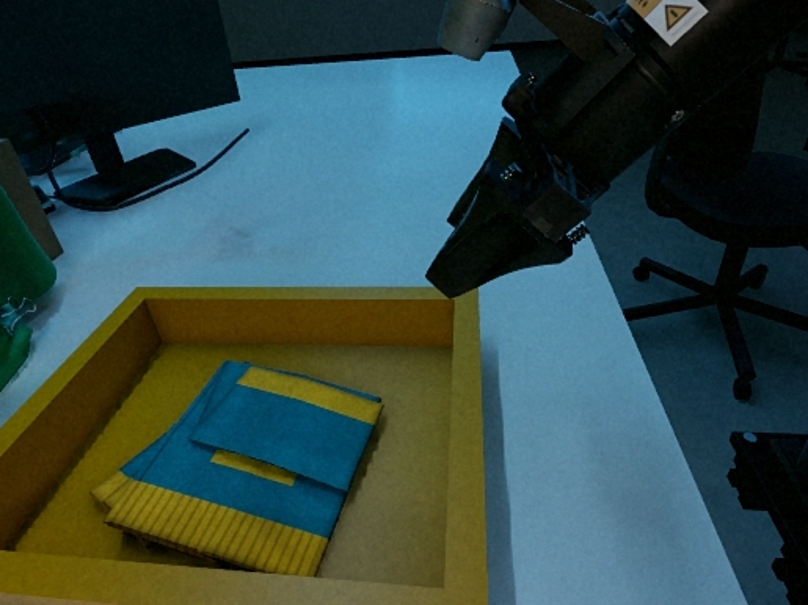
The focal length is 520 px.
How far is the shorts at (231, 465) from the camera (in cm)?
40.4
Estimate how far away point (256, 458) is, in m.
0.381
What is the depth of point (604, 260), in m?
2.012
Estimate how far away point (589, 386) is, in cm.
45.5
